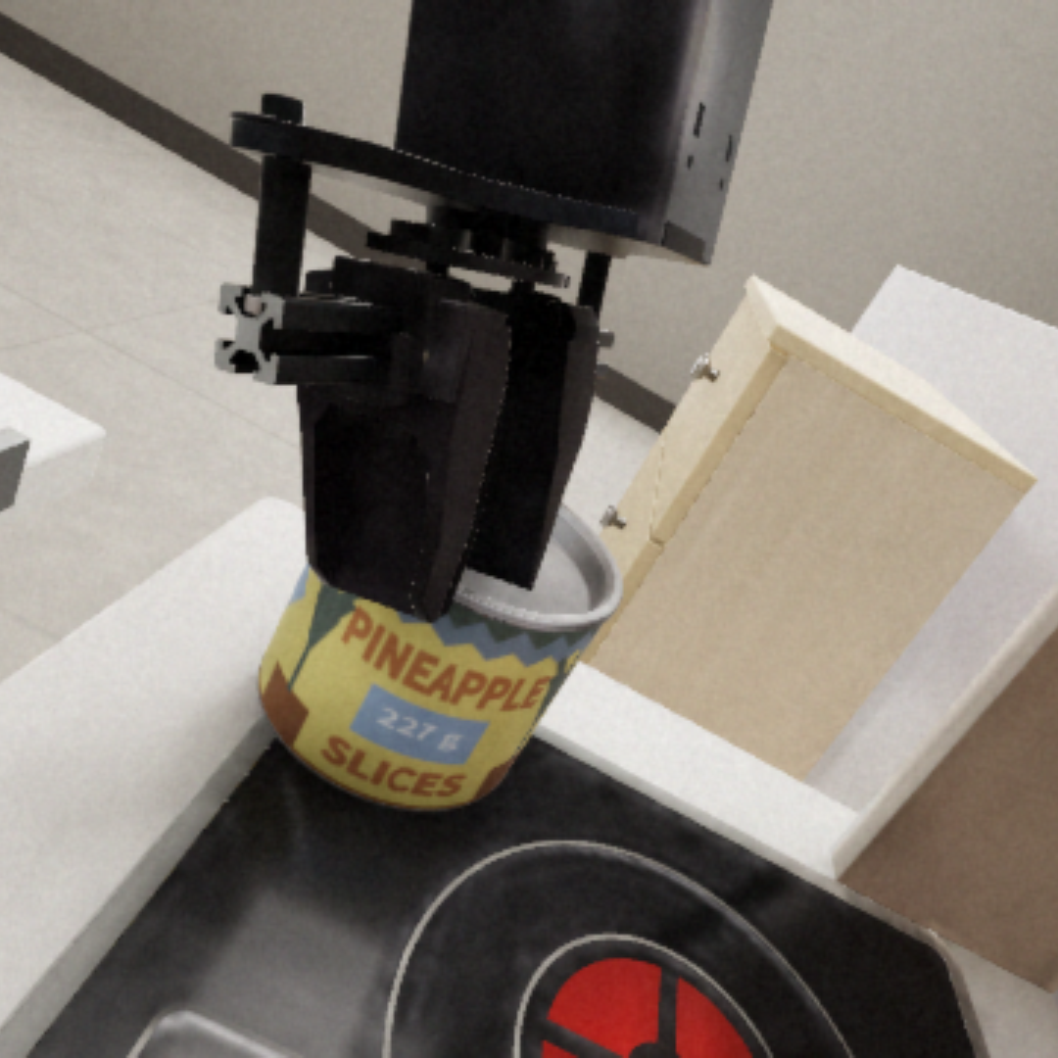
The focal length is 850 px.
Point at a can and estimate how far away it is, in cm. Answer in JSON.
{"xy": [465, 692], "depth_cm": 16.4}
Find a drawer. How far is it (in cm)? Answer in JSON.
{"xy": [689, 480], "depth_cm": 62.1}
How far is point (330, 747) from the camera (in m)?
0.170
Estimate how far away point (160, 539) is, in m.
1.041
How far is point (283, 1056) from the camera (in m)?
0.127
